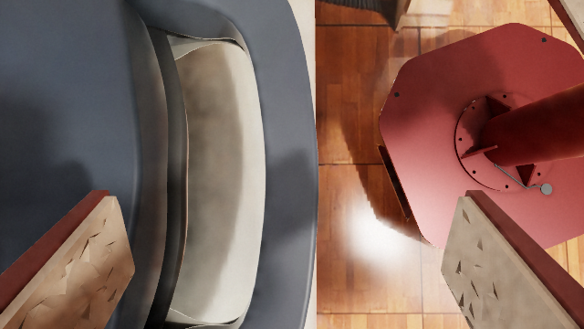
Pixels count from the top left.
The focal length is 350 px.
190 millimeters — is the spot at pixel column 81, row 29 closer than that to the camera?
Yes
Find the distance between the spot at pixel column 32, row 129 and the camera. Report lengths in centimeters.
10.8
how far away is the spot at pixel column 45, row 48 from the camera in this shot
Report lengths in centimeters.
11.3
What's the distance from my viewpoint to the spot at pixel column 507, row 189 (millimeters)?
871
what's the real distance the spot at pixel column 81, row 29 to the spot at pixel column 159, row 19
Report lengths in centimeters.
3.3
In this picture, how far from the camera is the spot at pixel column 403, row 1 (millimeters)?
1170
